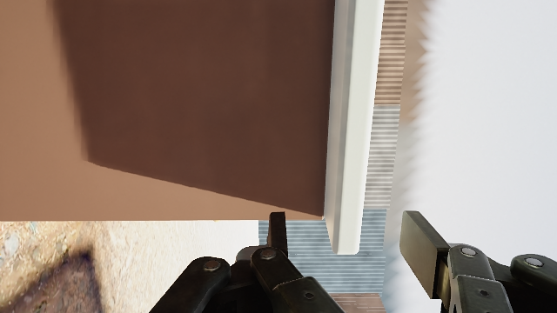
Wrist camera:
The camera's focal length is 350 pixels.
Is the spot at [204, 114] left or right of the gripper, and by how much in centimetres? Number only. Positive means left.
7.3
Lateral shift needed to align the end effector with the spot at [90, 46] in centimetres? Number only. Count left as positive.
13.1
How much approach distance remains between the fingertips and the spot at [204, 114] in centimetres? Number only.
5.0
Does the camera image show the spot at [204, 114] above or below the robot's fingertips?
above
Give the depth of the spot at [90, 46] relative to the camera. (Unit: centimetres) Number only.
18.9
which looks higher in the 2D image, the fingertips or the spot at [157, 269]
the fingertips
